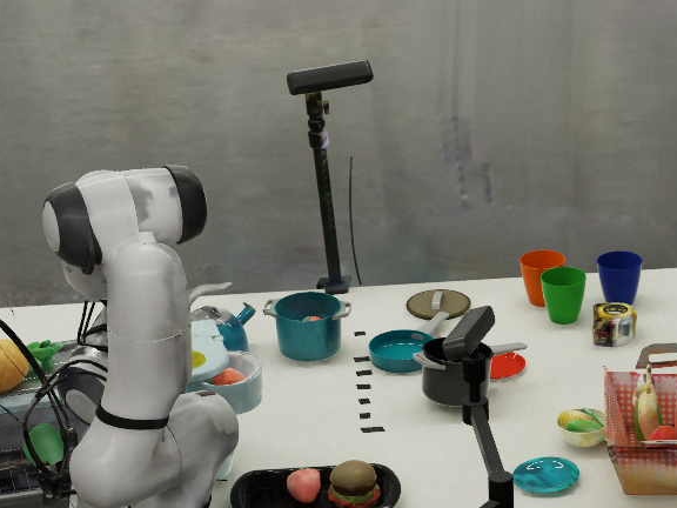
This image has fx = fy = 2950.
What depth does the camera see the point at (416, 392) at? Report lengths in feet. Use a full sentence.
The camera is separated from the point at (416, 392) by 15.8 feet.

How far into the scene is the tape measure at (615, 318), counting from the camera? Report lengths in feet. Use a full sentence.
The camera sees the tape measure at (615, 318) at a depth of 16.1 feet.

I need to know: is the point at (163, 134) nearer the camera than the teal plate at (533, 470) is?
No.

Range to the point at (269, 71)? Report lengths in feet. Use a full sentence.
The point at (269, 71) lies at roughly 17.4 feet from the camera.

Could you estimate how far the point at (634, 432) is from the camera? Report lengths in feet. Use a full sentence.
The range from the camera to the point at (634, 432) is 15.2 feet.

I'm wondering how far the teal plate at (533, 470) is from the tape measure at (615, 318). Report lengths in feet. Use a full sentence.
distance from the tape measure at (615, 318) to the teal plate at (533, 470) is roughly 1.5 feet

